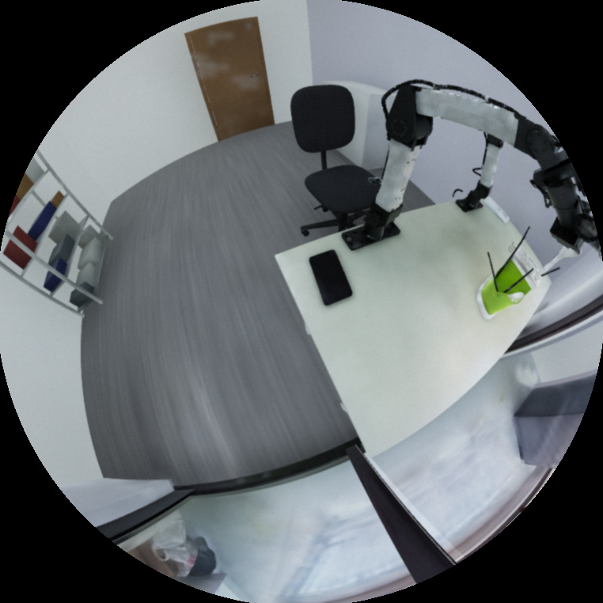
[request] How far apart are point (x=491, y=205) and the black phone at (x=332, y=285) in real space, point to point?
[reply] ~0.993 metres
[request] How far apart are point (x=314, y=316) and point (x=373, y=318) in real space, point to point?
[reply] ~0.154 metres
[request] How far apart are point (x=445, y=258) and point (x=211, y=450) in real space, point to point?
[reply] ~1.537 metres
[request] How far apart are point (x=270, y=388) and point (x=476, y=230) in real space, point to point?
[reply] ~1.318 metres
[request] Can you tell how far the black phone at (x=332, y=285) is from the camera?
[reply] Close to 0.554 metres.
[request] Which is farther from the spot the photo was taken from, point (x=476, y=230) or point (x=211, y=450)?
[reply] Point (x=211, y=450) is farther.
[request] From this vantage point, how far off is point (x=314, y=316)?
[reply] Around 0.532 metres.
